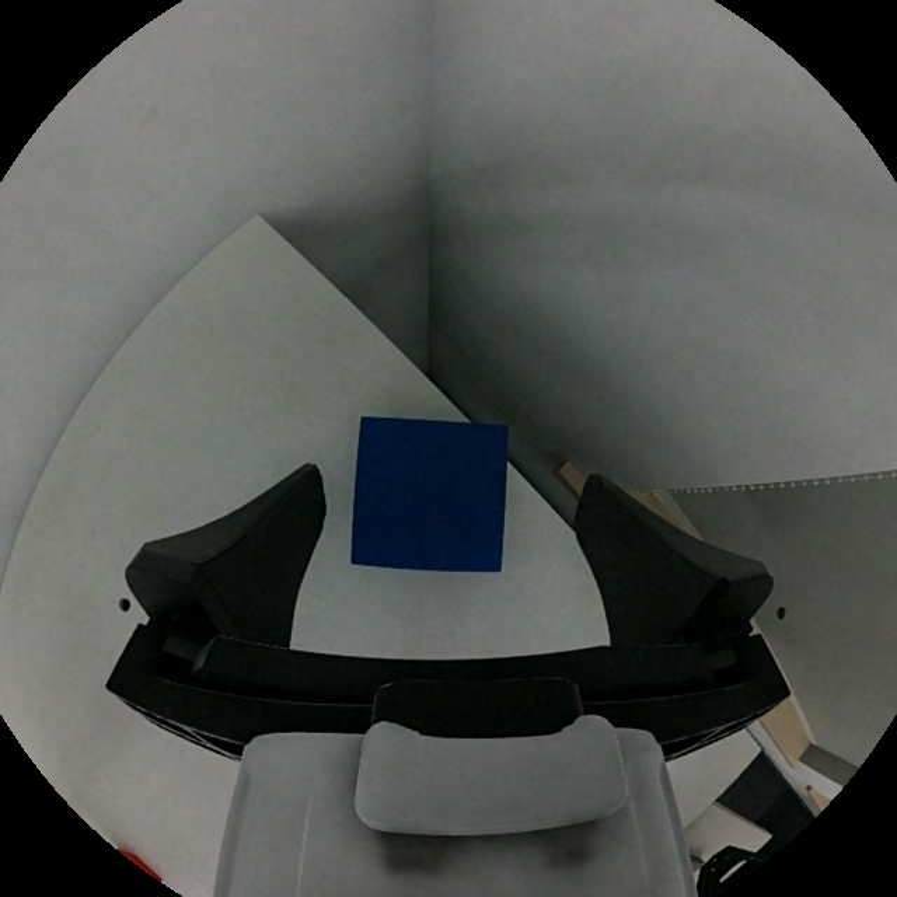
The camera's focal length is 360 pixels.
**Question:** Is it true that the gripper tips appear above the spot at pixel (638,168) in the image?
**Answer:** no

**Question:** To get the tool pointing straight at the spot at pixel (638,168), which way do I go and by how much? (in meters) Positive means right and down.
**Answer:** [+0.103, -0.145]

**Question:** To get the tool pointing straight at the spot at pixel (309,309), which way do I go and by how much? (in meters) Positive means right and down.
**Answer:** [-0.078, -0.056]

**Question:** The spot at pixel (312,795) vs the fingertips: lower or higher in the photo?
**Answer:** lower

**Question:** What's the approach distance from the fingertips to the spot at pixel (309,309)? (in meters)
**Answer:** 0.091

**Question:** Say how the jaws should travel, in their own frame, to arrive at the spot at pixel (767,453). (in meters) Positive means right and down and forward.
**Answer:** [+0.244, +0.025, +0.079]

